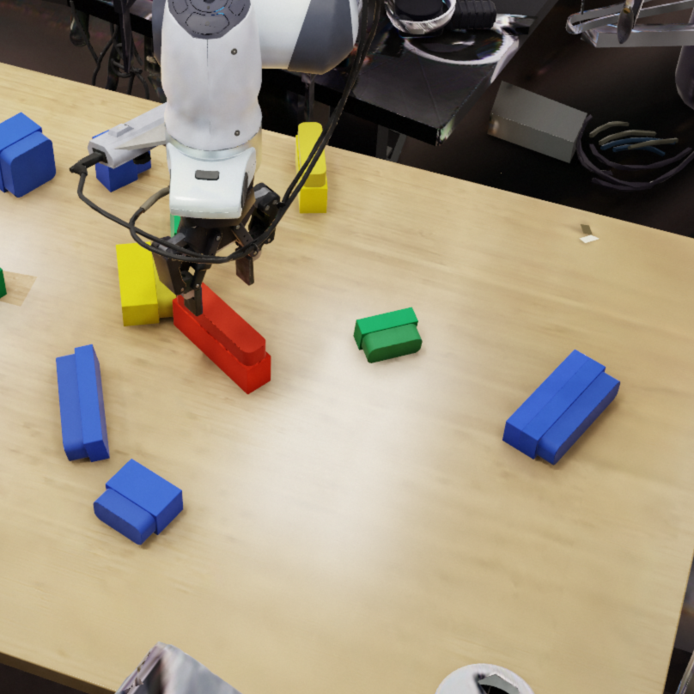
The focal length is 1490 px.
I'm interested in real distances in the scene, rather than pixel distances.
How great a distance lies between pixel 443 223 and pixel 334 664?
1.931ft

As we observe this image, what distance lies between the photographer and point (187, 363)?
155.0cm

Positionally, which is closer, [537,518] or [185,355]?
[537,518]

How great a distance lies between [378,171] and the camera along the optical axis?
1766 millimetres

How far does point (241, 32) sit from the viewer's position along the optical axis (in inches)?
48.74

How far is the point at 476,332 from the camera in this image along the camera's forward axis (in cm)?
159.8

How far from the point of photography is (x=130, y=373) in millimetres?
1537

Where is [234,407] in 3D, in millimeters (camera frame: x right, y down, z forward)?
(-115, 62, 1513)

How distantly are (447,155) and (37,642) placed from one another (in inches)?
72.86

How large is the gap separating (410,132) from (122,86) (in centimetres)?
141.0

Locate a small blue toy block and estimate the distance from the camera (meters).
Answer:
(123, 499), 1.393 meters

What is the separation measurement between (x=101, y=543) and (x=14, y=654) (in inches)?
5.37

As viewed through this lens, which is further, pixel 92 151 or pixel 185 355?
pixel 185 355

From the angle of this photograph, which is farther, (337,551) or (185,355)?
(185,355)

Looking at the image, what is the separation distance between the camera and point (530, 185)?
2.937 m

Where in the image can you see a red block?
(236, 340)

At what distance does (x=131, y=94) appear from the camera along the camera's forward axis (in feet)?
10.093

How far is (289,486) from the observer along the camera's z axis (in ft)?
4.754

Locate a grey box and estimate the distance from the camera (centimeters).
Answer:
[538, 114], 299.9 centimeters

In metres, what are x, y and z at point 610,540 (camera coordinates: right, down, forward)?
(0.251, 0.185, 1.424)
